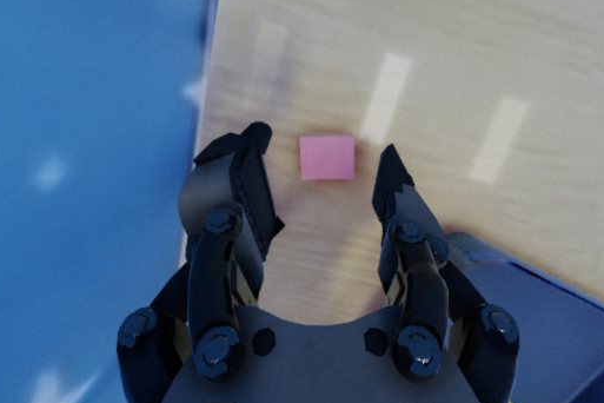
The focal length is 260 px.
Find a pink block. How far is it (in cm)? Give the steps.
Pixel: (325, 163)
Endpoints: (300, 156), (354, 156)
Size in the image = 354 - 300 = 54 px
True size ≈ 3.0 cm
Distance from the camera = focal length · true size / size in the image = 260 · 3.0 / 54 = 14.4 cm
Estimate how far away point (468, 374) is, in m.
0.061
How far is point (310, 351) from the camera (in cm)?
5.9
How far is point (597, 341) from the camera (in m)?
0.188
